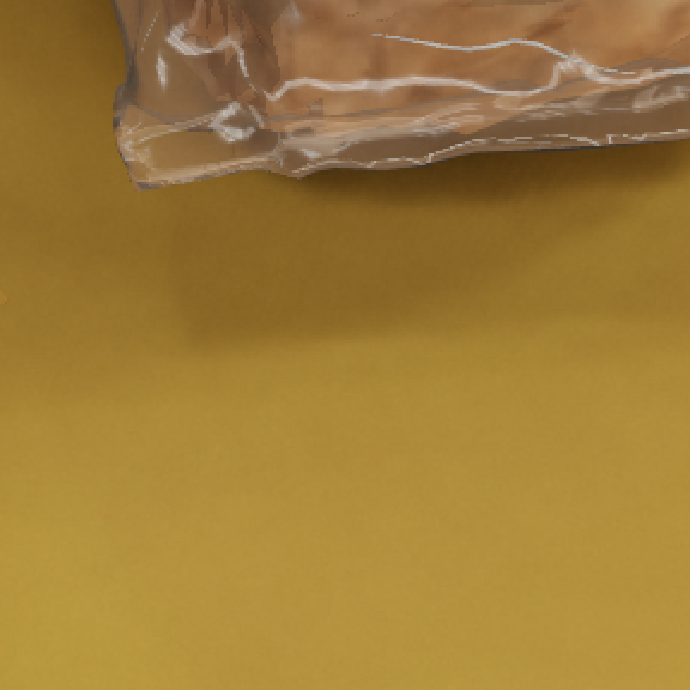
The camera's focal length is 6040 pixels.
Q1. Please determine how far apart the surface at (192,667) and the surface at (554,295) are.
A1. About 6.0 centimeters apart.

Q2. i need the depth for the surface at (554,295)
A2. 58.6 centimeters or so.

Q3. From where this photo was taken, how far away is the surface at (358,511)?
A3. 56.5 centimeters from the camera.

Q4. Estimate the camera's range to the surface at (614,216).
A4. 59.5 centimeters, roughly.

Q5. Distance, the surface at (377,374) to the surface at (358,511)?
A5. Looks like 1.9 centimeters.

